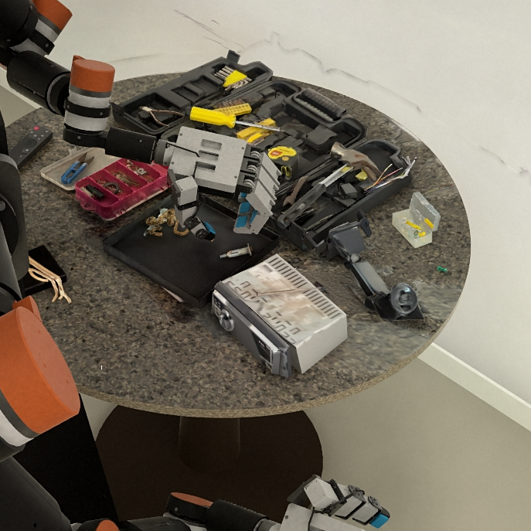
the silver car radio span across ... 0.20m
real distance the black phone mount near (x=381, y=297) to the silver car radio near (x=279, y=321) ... 0.20m
